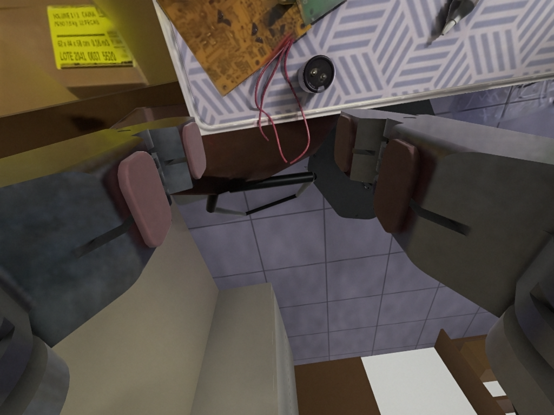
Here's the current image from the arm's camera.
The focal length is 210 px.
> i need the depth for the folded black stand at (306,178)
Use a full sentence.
From where the picture was taken, the folded black stand at (306,178) is about 57.5 centimetres away.
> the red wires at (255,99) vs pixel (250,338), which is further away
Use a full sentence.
When the red wires at (255,99) and pixel (250,338) are compared by camera distance, the farther is pixel (250,338).
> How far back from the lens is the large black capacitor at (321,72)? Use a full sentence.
Relative to the camera, the large black capacitor at (321,72) sits at a depth of 21.5 centimetres.
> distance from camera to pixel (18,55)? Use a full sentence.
Pixel (18,55) is at a depth of 30.7 centimetres.
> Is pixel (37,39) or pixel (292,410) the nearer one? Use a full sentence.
Between pixel (292,410) and pixel (37,39), the nearer to the camera turns out to be pixel (37,39).
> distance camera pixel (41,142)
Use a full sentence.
From the viewpoint of this photo, pixel (41,142) is 47.5 centimetres away.
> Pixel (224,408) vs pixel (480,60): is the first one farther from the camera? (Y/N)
Y.
